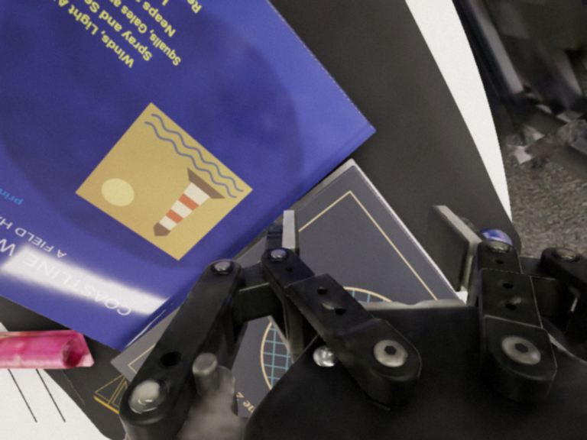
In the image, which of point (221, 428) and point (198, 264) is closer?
point (221, 428)

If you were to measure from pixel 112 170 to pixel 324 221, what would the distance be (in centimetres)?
13.0

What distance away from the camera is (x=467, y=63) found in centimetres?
23.1

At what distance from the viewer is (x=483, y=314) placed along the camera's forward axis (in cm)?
8.3

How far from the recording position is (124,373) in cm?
27.3

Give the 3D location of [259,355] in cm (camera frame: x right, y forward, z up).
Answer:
(-2.5, 25.4, -9.8)

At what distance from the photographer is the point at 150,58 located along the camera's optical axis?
179 millimetres

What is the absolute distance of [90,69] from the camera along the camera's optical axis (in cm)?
17.8

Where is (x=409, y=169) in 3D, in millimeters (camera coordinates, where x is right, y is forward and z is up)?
(83, 252, 36)

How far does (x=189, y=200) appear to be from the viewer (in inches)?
8.76

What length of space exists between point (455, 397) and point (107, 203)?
0.214 m

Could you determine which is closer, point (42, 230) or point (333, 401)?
point (333, 401)

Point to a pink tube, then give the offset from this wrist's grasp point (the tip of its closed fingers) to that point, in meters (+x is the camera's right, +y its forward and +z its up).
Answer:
(20, 355), offset (-0.270, 0.137, -0.117)

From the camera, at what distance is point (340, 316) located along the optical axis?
0.083m

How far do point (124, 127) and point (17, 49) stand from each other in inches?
2.21

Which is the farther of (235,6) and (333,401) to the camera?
(235,6)

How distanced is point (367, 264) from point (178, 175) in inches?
5.12

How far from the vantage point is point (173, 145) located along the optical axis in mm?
203
